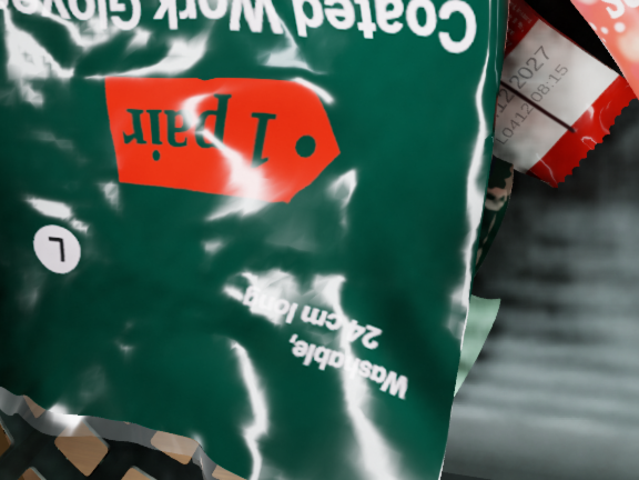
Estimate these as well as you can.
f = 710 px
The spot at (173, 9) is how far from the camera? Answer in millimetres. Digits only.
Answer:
158
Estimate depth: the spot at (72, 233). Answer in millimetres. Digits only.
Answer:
191
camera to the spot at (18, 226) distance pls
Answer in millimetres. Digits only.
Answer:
193
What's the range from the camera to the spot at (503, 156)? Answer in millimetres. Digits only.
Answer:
167
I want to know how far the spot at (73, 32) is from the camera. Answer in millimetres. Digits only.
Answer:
170
